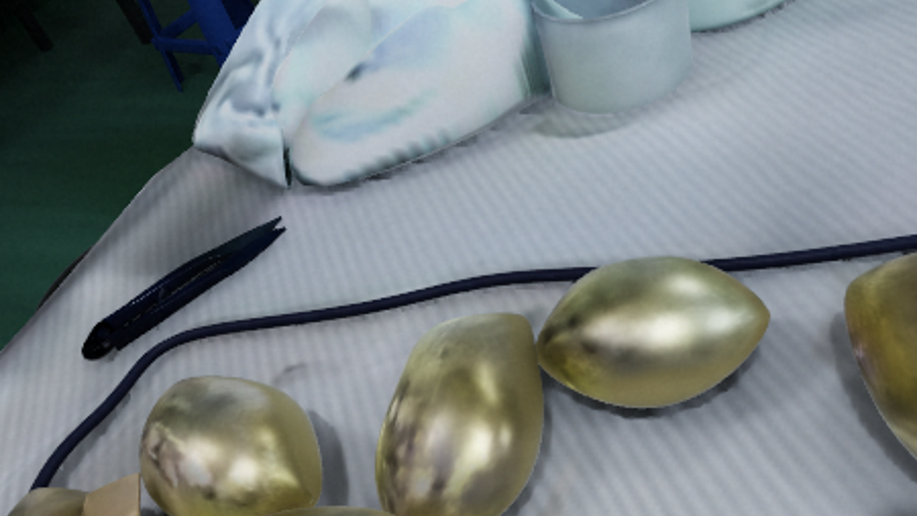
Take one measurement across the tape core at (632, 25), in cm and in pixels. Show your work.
Real size ≈ 7.5 cm
Opposite edges: (542, 48), (688, 11)
Apparent size = √((688 − 542)² + (48 − 11)²) = 151 px
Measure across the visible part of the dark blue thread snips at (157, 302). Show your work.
Real size ≈ 11.8 cm
Opposite edges: (81, 354), (282, 218)
Apparent size = √((282 − 81)² + (354 − 218)²) = 243 px
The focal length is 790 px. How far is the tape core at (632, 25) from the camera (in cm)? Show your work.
Distance from the camera = focal length × real size ÷ apparent size = 790 × 7.5 ÷ 151 = 39.2 cm
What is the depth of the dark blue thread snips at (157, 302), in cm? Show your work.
Distance from the camera = focal length × real size ÷ apparent size = 790 × 11.8 ÷ 243 = 38.4 cm
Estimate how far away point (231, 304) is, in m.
0.384
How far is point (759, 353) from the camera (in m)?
0.278
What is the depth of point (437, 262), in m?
0.364
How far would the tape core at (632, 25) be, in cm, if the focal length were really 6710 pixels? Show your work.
Distance from the camera = focal length × real size ÷ apparent size = 6710 × 7.5 ÷ 151 = 333.3 cm
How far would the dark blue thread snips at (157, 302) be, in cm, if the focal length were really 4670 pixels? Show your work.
Distance from the camera = focal length × real size ÷ apparent size = 4670 × 11.8 ÷ 243 = 226.8 cm
